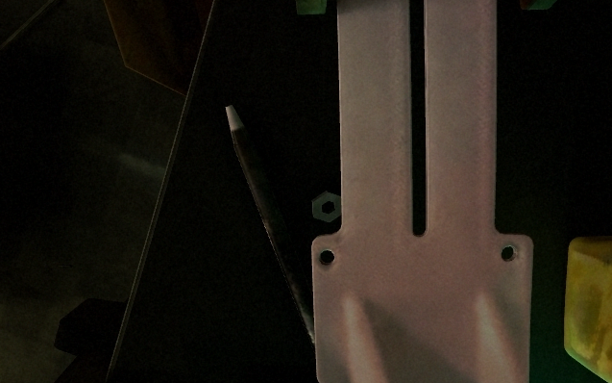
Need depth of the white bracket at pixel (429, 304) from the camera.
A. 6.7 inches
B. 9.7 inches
A. 6.7 inches
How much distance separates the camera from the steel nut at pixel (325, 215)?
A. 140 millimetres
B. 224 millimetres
B. 224 millimetres
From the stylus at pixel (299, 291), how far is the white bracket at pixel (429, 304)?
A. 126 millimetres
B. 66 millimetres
B. 66 millimetres
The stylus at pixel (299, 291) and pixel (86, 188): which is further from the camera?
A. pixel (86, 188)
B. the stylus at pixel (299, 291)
A. pixel (86, 188)
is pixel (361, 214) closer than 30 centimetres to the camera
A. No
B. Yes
B. Yes
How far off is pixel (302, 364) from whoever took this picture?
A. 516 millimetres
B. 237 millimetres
B. 237 millimetres
